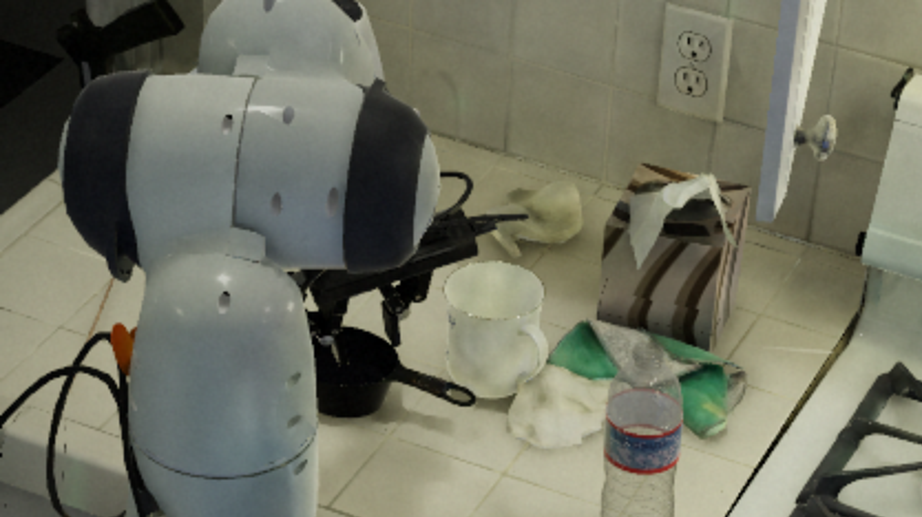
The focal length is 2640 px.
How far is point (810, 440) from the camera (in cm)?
237.8
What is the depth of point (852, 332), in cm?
251.8
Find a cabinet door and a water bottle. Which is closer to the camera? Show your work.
Cabinet door: pixel (794, 85), depth ≈ 175.1 cm
Water bottle: pixel (640, 496), depth ≈ 216.2 cm
Comparison: 175.1 < 216.2
Answer: cabinet door
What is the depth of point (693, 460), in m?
2.32
